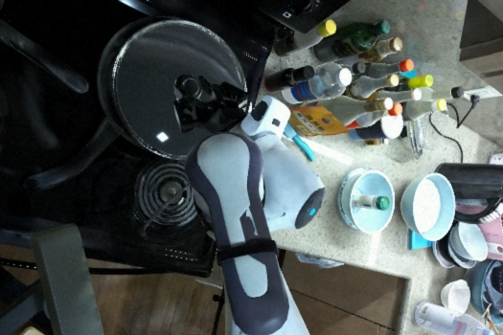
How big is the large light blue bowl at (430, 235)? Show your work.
Physical span ≈ 20.9 cm
Opposite edges: (427, 174), (427, 240)
Apparent span = 240 - 174 = 66 px
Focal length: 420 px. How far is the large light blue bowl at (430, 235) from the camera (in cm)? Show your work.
Depth = focal length × physical span / apparent span = 420 × 20.9 / 66 = 133.0 cm
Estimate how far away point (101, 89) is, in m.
0.807
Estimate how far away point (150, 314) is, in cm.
181.1
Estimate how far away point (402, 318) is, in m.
1.430
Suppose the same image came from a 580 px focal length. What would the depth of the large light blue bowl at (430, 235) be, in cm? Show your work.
Depth = focal length × physical span / apparent span = 580 × 20.9 / 66 = 183.7 cm
